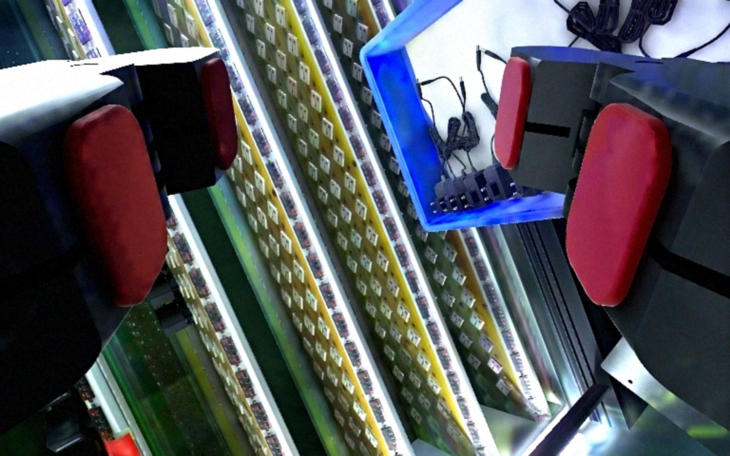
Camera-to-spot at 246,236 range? Approximately 46.5 inches
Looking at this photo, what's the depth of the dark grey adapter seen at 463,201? Approximately 34.8 inches
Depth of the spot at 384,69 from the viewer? Approximately 36.2 inches
